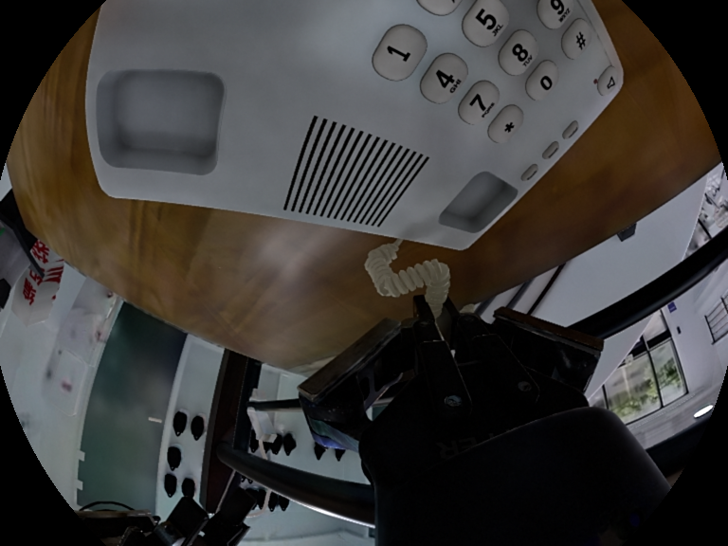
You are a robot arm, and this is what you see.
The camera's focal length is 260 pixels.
Q1. which is nearer, the coiled handset cord @ (432, 280) or the spot at pixel (384, 172)
A1. spot at pixel (384, 172)

Q2. how far away is the spot at pixel (552, 400) from the camera in this shot
Report lengths in centimeters. Round it.
A2. 6

Q3. Distance of the spot at pixel (275, 188) from the lens, in centimeters? Round it.
A3. 10

Q4. Does the spot at pixel (400, 199) lie farther from the camera than the spot at pixel (167, 177)? Reply YES or NO.
A4. YES

Q5. Estimate depth: the spot at pixel (255, 211). Report lengths in centimeters. Round it.
A5. 10

Q6. How far does the camera sit from the spot at pixel (482, 146), in centimeters? Round it.
A6. 10

Q7. Roughly how far is the coiled handset cord @ (432, 280) from the spot at pixel (384, 172) in the actual scene, in centimeters? Round it.
A7. 6

